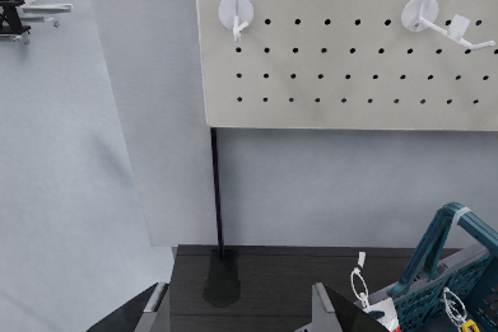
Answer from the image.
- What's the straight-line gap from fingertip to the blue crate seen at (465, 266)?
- About 14.0 inches.
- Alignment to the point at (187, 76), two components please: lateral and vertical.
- Adjust 2.7 inches to the left and 5.0 inches up.
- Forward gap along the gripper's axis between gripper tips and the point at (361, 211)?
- Around 14.3 inches forward.
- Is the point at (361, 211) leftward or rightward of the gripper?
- It's right for the point at (361, 211).
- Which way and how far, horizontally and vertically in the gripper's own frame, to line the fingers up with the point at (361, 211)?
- To center the point at (361, 211) on the tool axis, the gripper moves 6.9 inches to the right and 2.7 inches down.
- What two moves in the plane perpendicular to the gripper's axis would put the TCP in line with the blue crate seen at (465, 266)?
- The in-plane displacement from the gripper axis to the blue crate seen at (465, 266) amounts to 9.9 inches to the right and 3.6 inches down.
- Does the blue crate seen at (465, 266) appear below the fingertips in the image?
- No.
